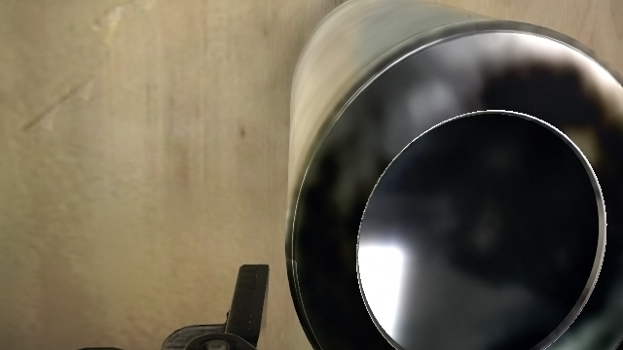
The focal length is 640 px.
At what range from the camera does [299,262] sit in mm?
135

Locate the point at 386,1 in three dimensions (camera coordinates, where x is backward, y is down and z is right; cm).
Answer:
(-21.0, -5.7, 2.5)

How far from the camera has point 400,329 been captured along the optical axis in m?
0.143

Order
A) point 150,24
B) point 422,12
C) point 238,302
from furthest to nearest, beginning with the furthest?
point 150,24
point 422,12
point 238,302

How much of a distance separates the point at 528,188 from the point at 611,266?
0.090ft

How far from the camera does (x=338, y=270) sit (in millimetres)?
135

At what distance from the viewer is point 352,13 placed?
21.8 cm

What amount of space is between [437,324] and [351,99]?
56 mm

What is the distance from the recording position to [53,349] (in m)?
0.317

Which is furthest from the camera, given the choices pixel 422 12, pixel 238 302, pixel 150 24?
pixel 150 24

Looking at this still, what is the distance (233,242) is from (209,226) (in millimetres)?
14

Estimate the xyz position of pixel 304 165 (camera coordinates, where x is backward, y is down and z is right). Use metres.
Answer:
(-0.129, -0.002, -0.001)

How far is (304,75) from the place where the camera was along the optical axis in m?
0.210

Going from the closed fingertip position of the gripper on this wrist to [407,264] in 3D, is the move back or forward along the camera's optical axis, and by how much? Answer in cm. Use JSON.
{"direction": "back", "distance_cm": 3.2}

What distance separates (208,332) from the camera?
12.6cm

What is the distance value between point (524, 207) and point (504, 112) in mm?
22

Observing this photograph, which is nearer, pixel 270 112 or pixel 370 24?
pixel 370 24

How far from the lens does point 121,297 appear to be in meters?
0.310

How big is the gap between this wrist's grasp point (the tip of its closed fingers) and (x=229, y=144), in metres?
0.145

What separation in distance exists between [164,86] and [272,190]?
0.221 feet

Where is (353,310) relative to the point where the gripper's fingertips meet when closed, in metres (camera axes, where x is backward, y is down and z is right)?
(0.031, 0.001, -0.023)

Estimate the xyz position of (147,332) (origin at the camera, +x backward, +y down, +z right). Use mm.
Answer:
(-316, 78, -81)

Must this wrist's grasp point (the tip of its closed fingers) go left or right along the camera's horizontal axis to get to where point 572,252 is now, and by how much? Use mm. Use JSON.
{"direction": "right", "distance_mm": 25}

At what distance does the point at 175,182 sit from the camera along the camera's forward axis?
294mm

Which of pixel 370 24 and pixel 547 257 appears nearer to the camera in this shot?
pixel 547 257

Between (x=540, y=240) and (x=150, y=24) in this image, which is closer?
(x=540, y=240)

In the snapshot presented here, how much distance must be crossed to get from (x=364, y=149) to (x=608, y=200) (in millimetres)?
53
